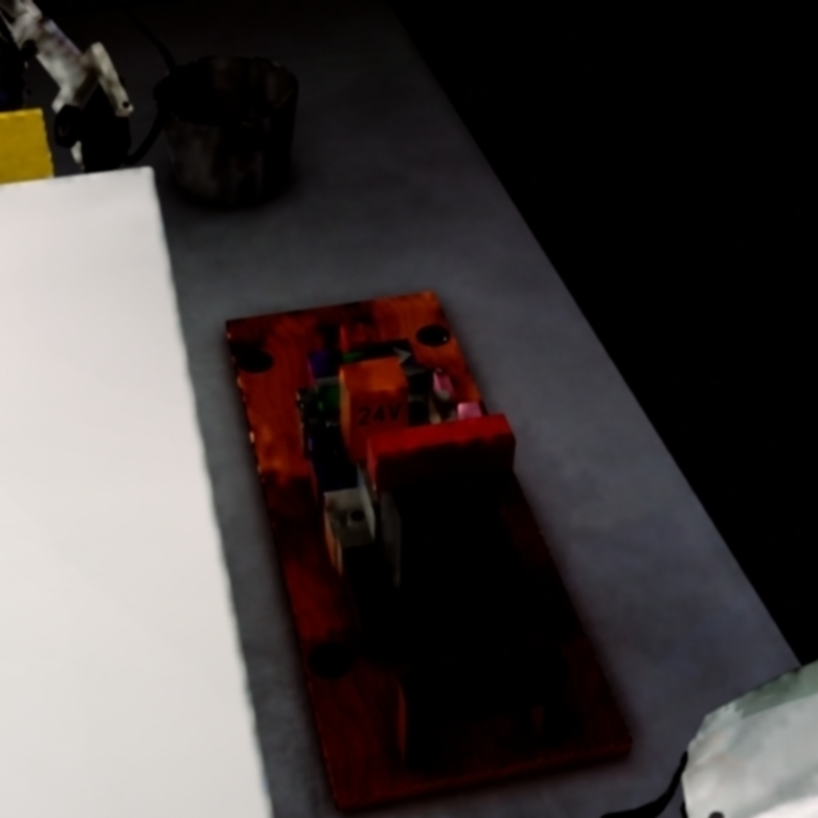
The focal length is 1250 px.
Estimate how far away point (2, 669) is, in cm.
24.3
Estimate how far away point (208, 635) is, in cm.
24.9
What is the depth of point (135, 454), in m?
0.287
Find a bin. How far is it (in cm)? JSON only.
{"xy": [222, 135], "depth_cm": 77.2}
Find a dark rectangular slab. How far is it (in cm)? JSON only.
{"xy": [509, 682], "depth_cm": 47.3}
